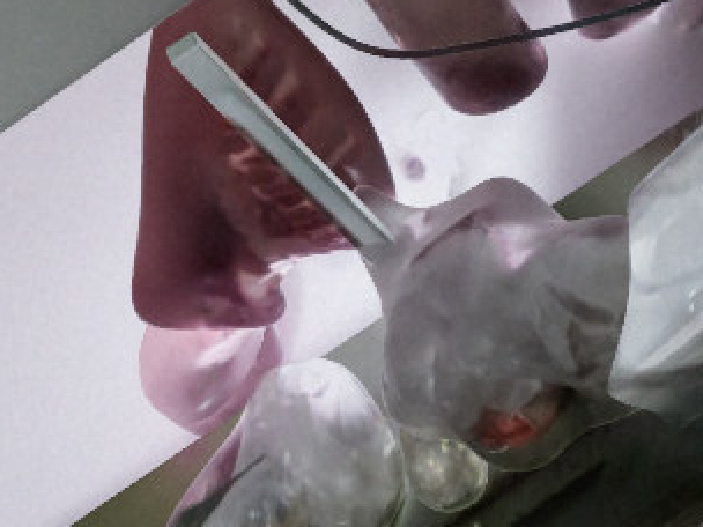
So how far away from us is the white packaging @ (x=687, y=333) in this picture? approx. 4.07 meters
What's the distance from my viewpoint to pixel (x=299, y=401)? approx. 4.33 meters
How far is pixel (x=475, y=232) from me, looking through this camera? approx. 4.22 meters
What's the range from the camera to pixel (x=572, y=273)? approx. 4.17 meters
